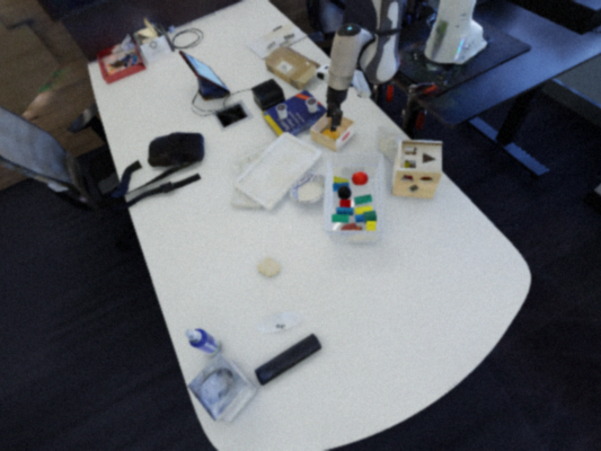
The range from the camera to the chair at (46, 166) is one hundred forty-seven centimetres.
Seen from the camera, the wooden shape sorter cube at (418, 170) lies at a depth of one hundred six centimetres.
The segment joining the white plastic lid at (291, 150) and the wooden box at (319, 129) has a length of seventeen centimetres.
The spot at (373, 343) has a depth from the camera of ninety-four centimetres.
